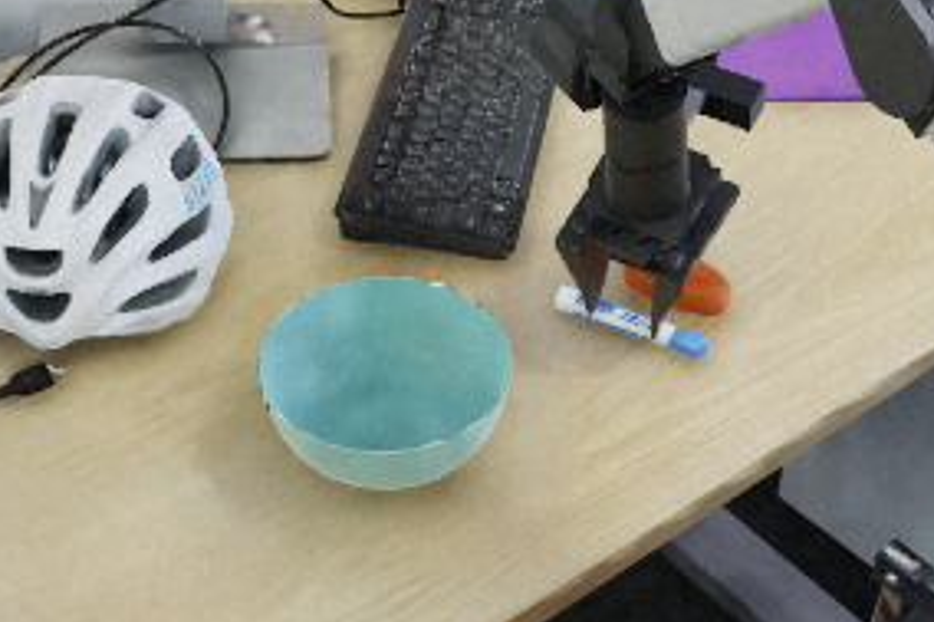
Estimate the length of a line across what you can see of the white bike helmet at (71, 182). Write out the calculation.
Real span ≈ 19.6 cm
Edges: (54, 76), (97, 335)
Span in the image = √((97 - 54)² + (335 - 76)²) = 263 px
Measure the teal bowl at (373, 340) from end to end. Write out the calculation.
Real span ≈ 16.7 cm
Edges: (260, 383), (509, 383)
Span in the image = 509 - 260 = 249 px
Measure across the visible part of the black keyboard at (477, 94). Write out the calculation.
Real span ≈ 14.2 cm
Edges: (382, 72), (549, 112)
Span in the image = √((549 - 382)² + (112 - 72)²) = 172 px
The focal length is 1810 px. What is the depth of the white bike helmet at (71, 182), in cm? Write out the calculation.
Depth = focal length × real span / span in the image = 1810 × 19.6 / 263 = 134.9 cm
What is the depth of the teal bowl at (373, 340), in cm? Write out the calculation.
Depth = focal length × real span / span in the image = 1810 × 16.7 / 249 = 121.4 cm
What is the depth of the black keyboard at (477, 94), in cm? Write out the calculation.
Depth = focal length × real span / span in the image = 1810 × 14.2 / 172 = 149.4 cm
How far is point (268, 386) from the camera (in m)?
1.216
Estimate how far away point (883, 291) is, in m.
1.403
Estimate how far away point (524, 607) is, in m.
1.169
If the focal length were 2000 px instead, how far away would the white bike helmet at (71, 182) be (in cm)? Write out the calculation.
Depth = focal length × real span / span in the image = 2000 × 19.6 / 263 = 149.0 cm
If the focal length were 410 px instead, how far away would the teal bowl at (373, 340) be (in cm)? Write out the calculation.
Depth = focal length × real span / span in the image = 410 × 16.7 / 249 = 27.5 cm
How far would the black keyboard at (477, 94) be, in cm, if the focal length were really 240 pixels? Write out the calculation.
Depth = focal length × real span / span in the image = 240 × 14.2 / 172 = 19.8 cm
